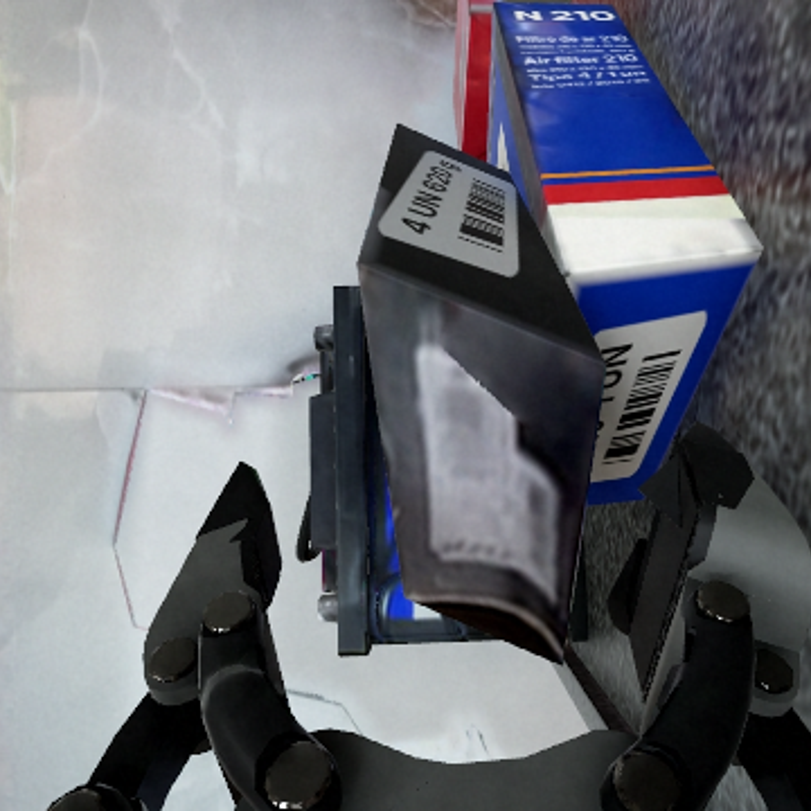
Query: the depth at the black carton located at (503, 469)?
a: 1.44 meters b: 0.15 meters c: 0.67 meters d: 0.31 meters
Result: b
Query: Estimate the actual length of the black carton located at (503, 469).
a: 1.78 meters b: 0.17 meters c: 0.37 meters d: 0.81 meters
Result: b
